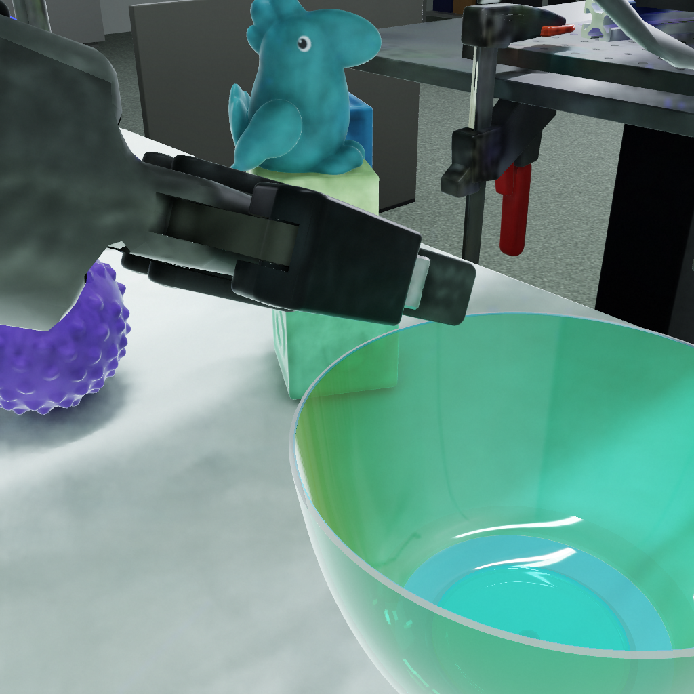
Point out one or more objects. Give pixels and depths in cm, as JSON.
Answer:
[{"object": "teal toy", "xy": [304, 118], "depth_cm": 34.1}]

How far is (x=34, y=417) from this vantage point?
383mm

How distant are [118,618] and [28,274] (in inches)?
5.64

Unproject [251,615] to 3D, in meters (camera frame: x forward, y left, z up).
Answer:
(0.277, 0.033, -0.092)

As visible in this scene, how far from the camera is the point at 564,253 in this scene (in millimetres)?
2169

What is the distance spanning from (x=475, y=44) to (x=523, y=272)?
5.235ft

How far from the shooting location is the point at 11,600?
0.284 m

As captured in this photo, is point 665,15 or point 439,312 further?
point 665,15

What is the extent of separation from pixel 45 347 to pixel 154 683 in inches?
5.95

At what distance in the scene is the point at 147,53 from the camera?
1.756 meters

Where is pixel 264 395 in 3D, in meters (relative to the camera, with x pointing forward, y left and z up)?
(0.398, 0.040, -0.024)

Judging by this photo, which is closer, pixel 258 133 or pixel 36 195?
pixel 36 195

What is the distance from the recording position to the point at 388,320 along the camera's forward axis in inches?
8.58

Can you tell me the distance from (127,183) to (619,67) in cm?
43.2

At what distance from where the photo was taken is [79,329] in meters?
0.347

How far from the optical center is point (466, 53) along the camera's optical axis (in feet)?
1.992

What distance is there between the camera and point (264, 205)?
7.26 inches

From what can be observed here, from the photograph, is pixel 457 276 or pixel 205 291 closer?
pixel 205 291
